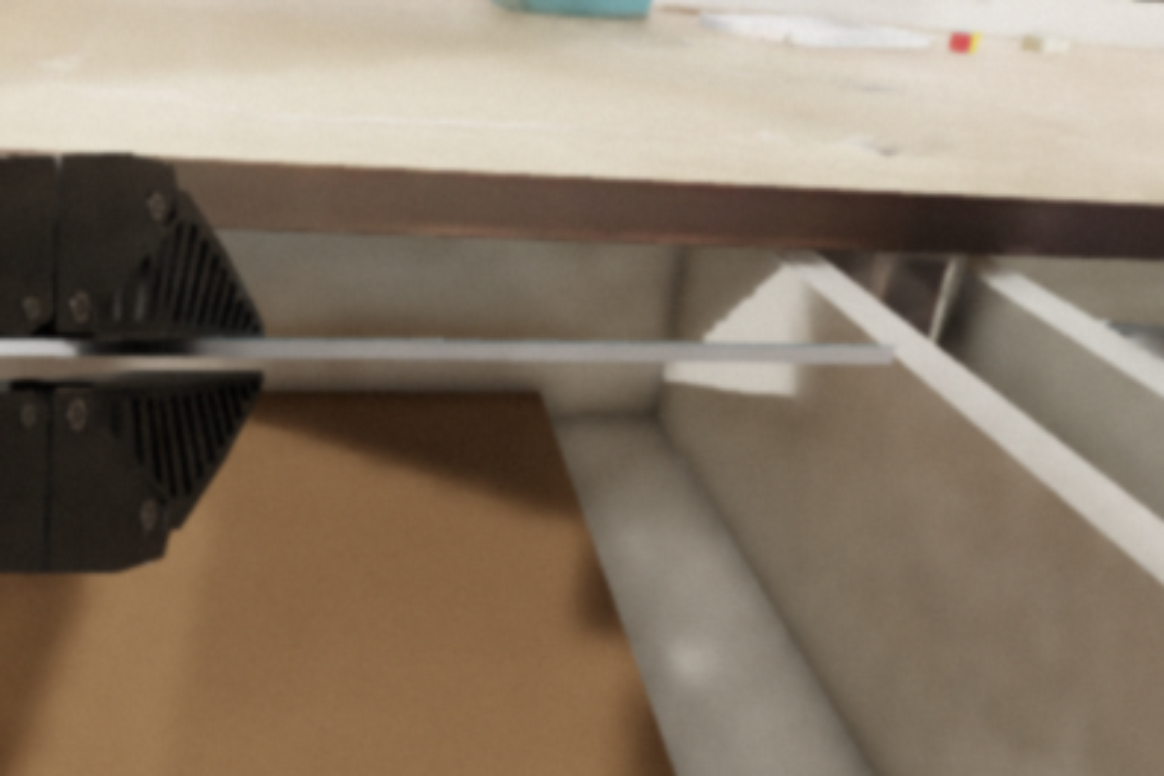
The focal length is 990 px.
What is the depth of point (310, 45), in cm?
50.9
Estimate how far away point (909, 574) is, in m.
0.272
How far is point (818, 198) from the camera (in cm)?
33.2
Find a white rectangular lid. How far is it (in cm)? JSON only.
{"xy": [868, 30], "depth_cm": 86.2}
